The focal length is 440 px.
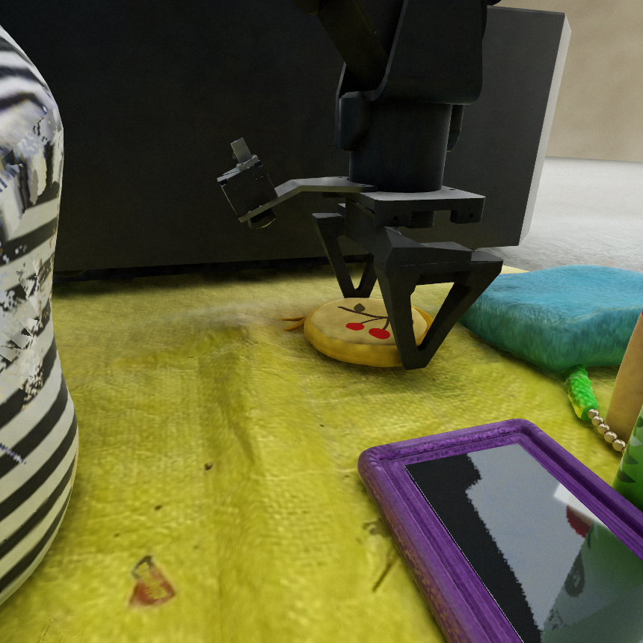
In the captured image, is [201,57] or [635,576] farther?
[201,57]

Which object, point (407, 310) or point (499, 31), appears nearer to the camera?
point (407, 310)

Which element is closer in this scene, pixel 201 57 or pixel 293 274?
pixel 201 57

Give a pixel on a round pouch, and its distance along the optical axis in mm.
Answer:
[374, 340], 277 mm

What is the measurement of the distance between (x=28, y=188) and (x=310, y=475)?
0.482 ft

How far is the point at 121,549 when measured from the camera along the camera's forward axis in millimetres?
157

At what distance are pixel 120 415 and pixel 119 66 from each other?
0.857 feet

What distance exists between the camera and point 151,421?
0.738 feet

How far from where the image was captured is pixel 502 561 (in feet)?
0.465

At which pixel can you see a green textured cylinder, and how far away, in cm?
(582, 398), 23.0 cm

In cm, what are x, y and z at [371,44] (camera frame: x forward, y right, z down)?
(22.2, 2.5, -13.7)

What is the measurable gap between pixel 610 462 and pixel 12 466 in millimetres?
239

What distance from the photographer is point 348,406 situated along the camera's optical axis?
240 millimetres

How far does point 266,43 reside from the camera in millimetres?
347

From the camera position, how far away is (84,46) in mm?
320

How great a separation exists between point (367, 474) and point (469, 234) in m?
0.346

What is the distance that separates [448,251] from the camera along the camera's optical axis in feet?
0.718

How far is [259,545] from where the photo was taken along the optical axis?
0.476 ft

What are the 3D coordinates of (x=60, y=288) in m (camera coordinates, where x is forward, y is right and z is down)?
(0.408, -0.242, -0.030)
